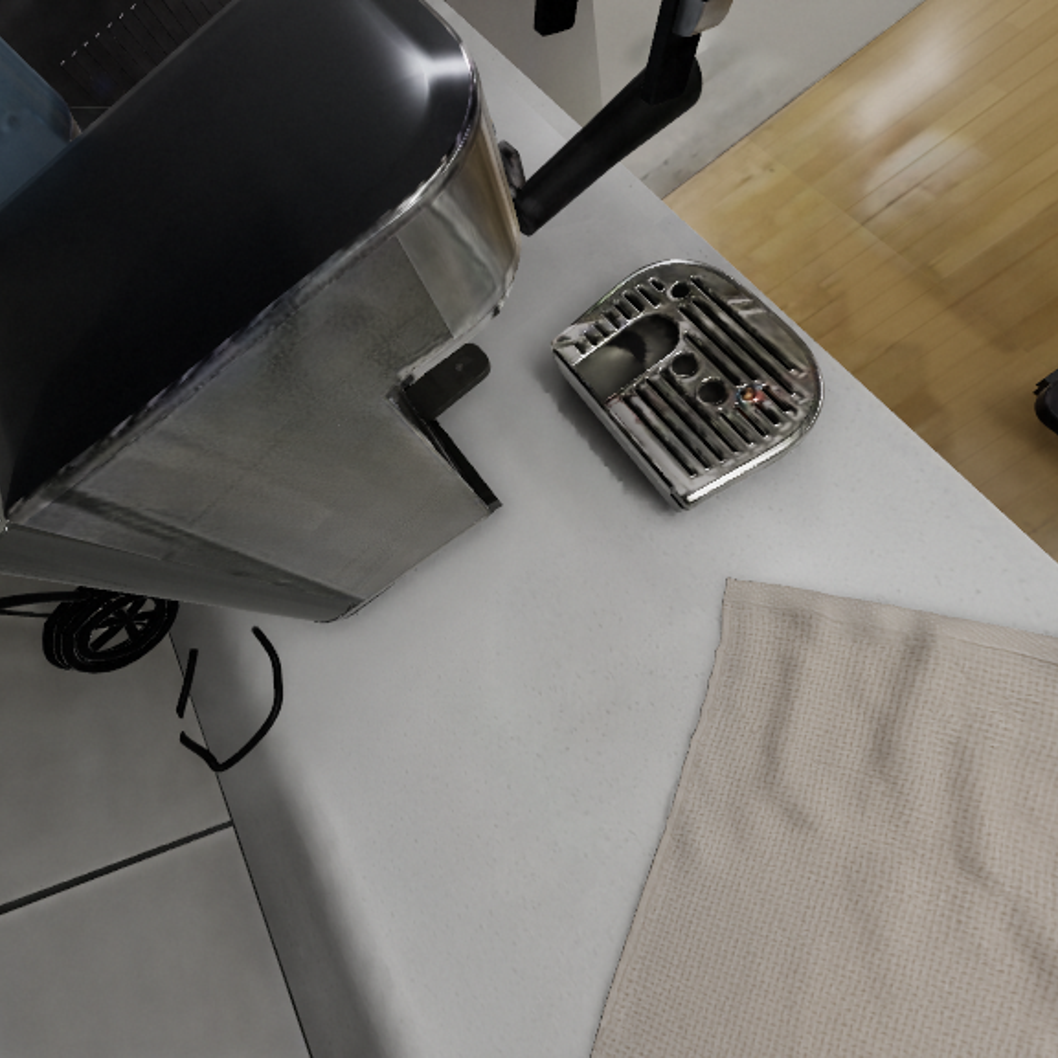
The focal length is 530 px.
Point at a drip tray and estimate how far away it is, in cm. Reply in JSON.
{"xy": [627, 349], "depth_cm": 42.8}
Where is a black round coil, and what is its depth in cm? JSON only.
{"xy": [74, 640], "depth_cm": 37.7}
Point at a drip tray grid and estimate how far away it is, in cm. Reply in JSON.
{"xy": [799, 373], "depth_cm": 37.1}
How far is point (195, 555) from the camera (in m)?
0.275
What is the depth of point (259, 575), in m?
0.325
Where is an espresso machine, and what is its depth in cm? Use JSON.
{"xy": [261, 456], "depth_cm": 24.3}
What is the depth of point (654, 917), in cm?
35.6
